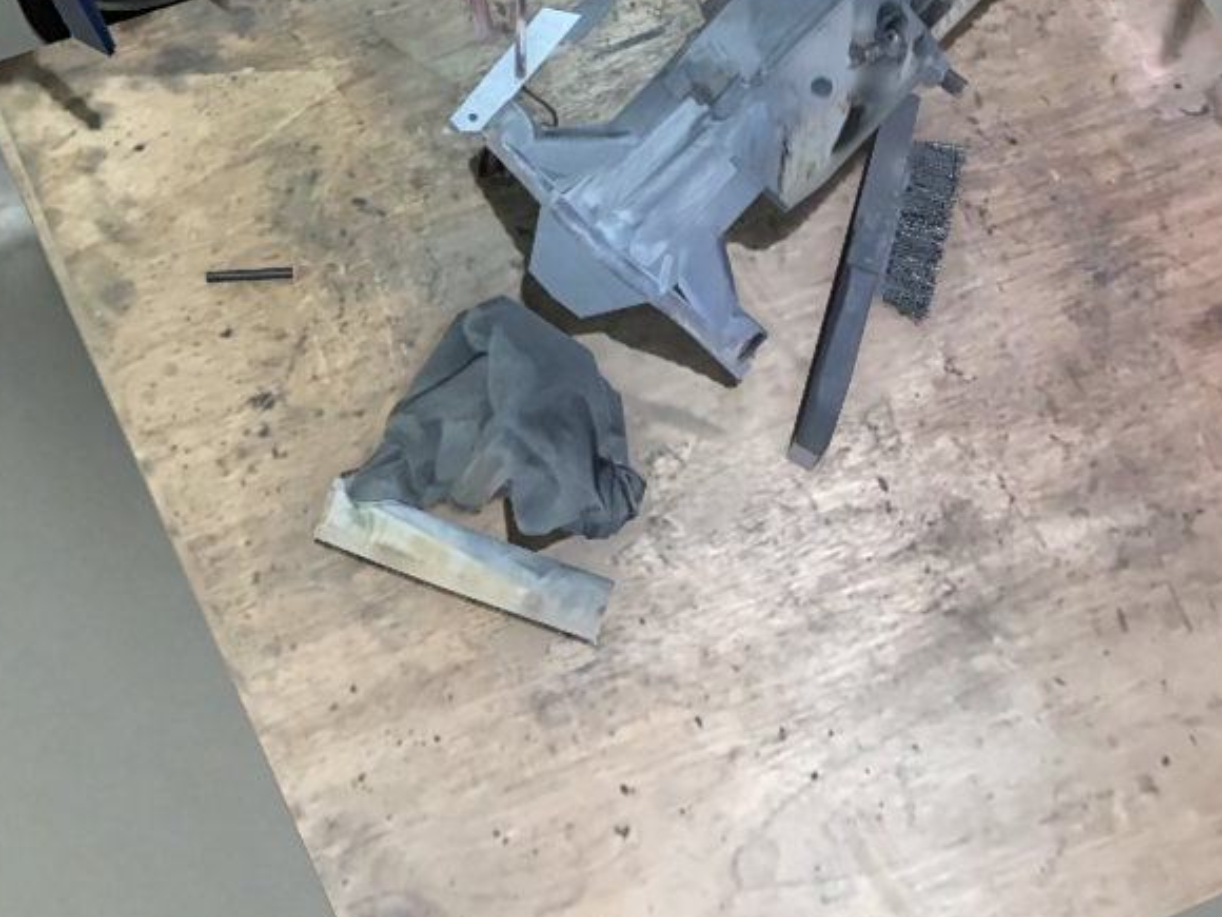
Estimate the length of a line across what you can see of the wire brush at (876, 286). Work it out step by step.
Actual size ≈ 5.3 cm
Edges: (834, 275), (930, 301)
Size in pixels = √((930 - 834)² + (301 - 275)²) = 99 px
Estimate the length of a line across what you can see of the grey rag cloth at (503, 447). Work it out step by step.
Actual size ≈ 12.9 cm
Edges: (413, 381), (617, 531)
Size in pixels = √((617 - 413)² + (531 - 381)²) = 253 px
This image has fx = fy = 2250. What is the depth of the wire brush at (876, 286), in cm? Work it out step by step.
Distance = focal length · actual size / size in pixels = 2250 · 5.3 / 99 = 120.5 cm
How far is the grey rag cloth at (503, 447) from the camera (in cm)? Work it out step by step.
Distance = focal length · actual size / size in pixels = 2250 · 12.9 / 253 = 114.7 cm
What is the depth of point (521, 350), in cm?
113.8
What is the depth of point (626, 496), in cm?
112.5
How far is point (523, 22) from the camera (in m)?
1.23
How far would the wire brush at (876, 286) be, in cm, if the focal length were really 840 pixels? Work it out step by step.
Distance = focal length · actual size / size in pixels = 840 · 5.3 / 99 = 45.0 cm
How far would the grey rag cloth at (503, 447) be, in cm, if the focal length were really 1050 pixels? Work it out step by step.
Distance = focal length · actual size / size in pixels = 1050 · 12.9 / 253 = 53.5 cm
